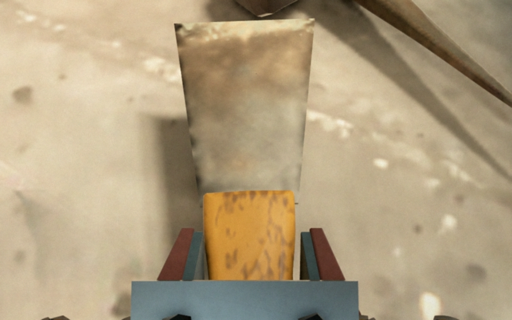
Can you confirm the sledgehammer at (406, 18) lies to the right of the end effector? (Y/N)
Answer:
Y
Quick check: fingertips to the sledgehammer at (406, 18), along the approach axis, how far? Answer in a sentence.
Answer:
The forward distance from the fingertips along the tool axis to the sledgehammer at (406, 18) is 4.3 in.
